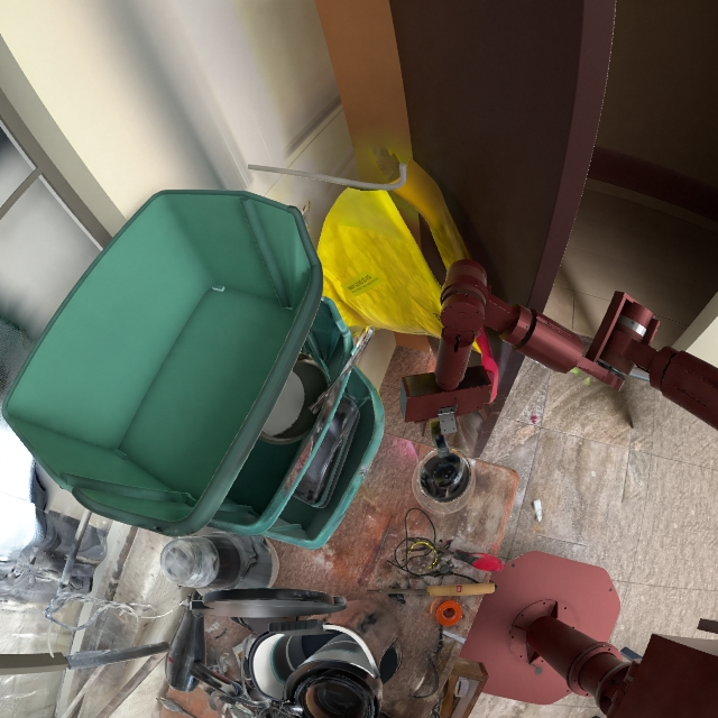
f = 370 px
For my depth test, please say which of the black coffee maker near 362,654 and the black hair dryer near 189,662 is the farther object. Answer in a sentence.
The black hair dryer, it's more distant.
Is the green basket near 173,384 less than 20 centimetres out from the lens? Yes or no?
No
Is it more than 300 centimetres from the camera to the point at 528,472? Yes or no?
No
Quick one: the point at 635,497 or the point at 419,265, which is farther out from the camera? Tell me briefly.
Looks like the point at 635,497.
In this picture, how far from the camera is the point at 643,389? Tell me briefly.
Depth: 143.8 centimetres.
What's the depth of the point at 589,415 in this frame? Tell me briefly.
145.4 centimetres from the camera.
